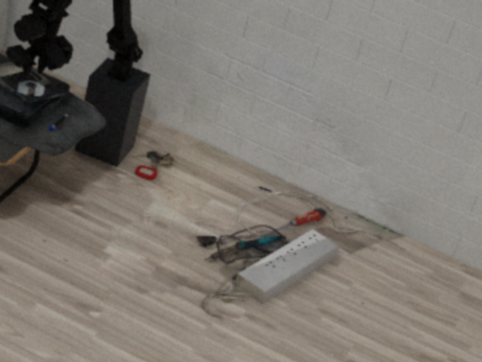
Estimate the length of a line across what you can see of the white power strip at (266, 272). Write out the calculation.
Actual span ≈ 11.1 cm
Opposite edges: (259, 260), (280, 292)
Span in the image = √((280 − 259)² + (292 − 260)²) = 38 px
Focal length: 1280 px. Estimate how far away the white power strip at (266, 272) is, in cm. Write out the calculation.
Distance = focal length × actual span ÷ span in the image = 1280 × 11.1 ÷ 38 = 373.9 cm
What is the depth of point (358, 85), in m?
3.738
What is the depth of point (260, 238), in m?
3.710
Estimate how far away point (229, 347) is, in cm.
335.6
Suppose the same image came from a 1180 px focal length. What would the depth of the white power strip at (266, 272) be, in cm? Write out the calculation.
Distance = focal length × actual span ÷ span in the image = 1180 × 11.1 ÷ 38 = 344.7 cm
